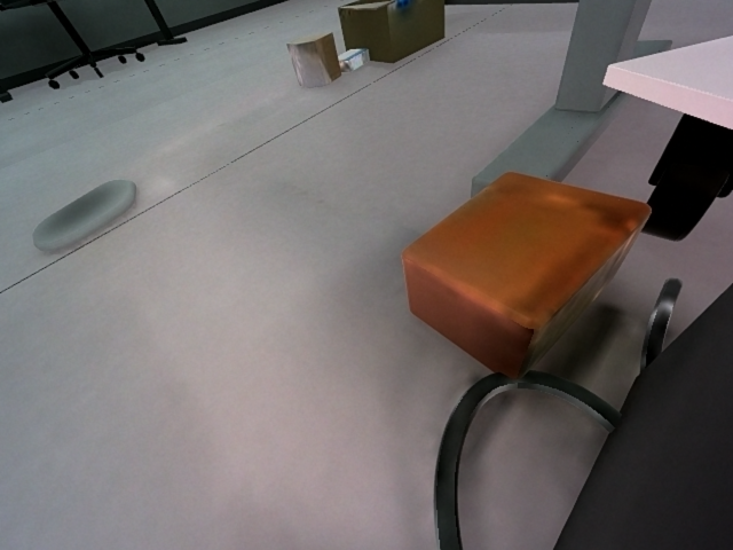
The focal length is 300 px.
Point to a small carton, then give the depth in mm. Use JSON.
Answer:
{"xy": [312, 68], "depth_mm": 773}

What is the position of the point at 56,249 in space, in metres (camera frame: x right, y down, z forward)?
(-0.459, -0.038, 0.446)

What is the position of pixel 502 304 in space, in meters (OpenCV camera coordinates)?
(0.072, 0.016, 0.160)

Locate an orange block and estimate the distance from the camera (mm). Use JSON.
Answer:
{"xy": [527, 226], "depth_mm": 196}

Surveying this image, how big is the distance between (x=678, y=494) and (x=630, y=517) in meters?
0.03

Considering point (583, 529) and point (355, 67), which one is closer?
point (583, 529)

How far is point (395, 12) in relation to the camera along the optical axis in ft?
2.48

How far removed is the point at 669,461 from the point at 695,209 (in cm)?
21.0

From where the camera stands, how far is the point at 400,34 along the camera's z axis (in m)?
0.79

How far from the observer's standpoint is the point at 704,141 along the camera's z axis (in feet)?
0.64

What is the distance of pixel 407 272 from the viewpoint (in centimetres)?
21.0

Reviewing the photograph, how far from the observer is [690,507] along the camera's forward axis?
6.7 centimetres

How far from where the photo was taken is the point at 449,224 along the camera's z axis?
213 millimetres

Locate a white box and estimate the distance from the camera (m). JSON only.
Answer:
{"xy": [347, 62], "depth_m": 0.822}

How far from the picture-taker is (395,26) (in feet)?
2.54

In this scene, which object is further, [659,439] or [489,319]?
[489,319]

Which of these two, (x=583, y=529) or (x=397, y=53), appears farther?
(x=397, y=53)

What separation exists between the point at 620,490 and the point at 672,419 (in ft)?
0.10

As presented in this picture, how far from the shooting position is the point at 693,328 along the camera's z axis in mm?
137
